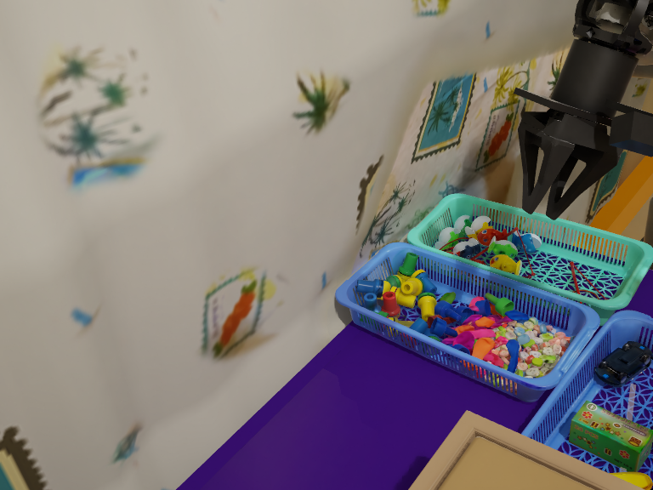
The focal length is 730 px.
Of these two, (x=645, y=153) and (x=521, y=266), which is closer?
(x=645, y=153)

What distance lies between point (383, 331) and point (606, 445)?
0.278 m

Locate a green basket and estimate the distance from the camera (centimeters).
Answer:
[629, 287], 81.4 centimeters

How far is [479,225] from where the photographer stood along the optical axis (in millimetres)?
975

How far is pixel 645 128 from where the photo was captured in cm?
55.6

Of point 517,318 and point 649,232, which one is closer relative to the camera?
point 517,318

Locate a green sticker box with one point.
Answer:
[619, 434]

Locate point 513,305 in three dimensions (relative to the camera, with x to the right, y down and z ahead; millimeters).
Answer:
(217, 71, 852)

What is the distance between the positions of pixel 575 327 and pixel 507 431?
0.919 ft

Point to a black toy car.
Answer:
(626,356)

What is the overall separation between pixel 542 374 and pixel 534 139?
10.33 inches

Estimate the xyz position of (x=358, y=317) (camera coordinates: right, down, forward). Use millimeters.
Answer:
(38, 86, 868)

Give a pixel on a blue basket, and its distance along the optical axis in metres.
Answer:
(622, 323), 0.781 metres

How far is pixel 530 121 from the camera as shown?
0.656 metres

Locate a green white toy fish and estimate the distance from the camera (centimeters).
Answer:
(503, 248), 93.2 centimeters

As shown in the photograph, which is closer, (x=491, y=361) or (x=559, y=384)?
(x=559, y=384)

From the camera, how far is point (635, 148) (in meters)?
0.571

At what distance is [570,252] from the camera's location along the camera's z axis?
93.6cm

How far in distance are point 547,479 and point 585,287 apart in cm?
40.9

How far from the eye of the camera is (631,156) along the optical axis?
6.379 feet

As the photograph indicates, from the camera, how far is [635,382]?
75.9 cm

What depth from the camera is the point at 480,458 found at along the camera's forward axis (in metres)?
0.544
